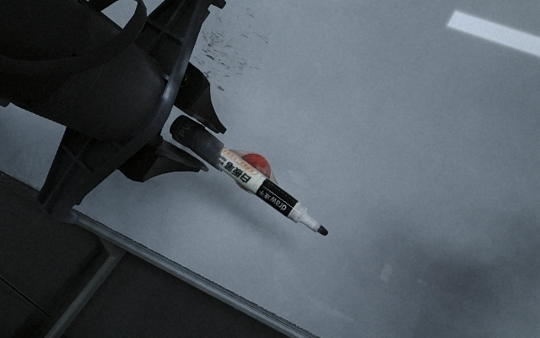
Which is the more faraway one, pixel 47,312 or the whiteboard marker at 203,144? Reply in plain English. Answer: Pixel 47,312 is the more distant one.
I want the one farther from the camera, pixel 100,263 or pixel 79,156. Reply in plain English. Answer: Probably pixel 100,263.
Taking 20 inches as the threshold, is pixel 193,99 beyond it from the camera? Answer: No.
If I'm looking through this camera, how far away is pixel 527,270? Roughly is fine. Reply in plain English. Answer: Looks like 13 inches.
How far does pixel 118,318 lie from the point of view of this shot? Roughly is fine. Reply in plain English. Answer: About 42 inches.
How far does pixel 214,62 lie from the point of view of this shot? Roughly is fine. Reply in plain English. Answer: 15 inches, roughly.
